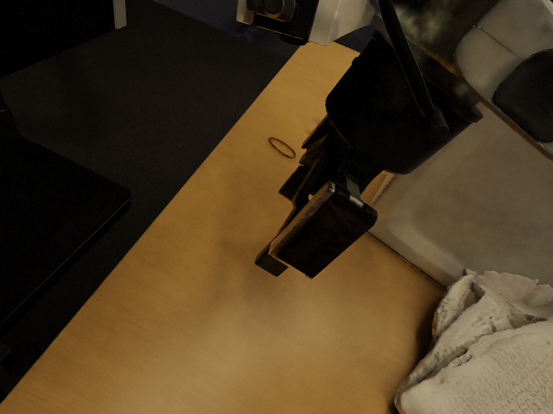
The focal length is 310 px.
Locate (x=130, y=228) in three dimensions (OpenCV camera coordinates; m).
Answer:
(-0.549, 0.081, 1.129)

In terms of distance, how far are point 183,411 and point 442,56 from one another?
0.282 meters

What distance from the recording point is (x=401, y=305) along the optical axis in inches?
14.19

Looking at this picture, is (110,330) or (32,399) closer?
(32,399)

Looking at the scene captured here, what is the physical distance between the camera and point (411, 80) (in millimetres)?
130

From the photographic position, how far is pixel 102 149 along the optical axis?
133.4 centimetres

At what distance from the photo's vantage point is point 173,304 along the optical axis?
282mm

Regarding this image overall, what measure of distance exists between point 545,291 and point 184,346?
0.362m

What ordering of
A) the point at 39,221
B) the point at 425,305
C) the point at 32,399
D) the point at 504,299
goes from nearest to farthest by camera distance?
1. the point at 32,399
2. the point at 39,221
3. the point at 504,299
4. the point at 425,305

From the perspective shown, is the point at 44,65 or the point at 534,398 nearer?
the point at 534,398

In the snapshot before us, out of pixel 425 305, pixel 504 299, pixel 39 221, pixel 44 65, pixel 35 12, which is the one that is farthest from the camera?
pixel 44 65

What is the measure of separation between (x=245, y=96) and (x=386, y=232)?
5.873ft

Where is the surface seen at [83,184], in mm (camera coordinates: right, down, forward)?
(-211, -25, 324)

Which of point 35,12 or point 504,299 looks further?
point 35,12

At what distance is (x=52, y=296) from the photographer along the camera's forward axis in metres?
0.908

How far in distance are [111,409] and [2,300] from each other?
0.122m

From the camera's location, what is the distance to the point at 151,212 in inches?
47.32

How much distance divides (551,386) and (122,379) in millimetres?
333

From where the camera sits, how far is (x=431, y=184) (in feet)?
1.099

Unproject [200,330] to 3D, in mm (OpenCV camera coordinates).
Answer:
(-69, 111, 275)

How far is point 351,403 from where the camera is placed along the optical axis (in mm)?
277

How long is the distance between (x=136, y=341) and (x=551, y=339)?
0.352 meters

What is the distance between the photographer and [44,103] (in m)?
1.409
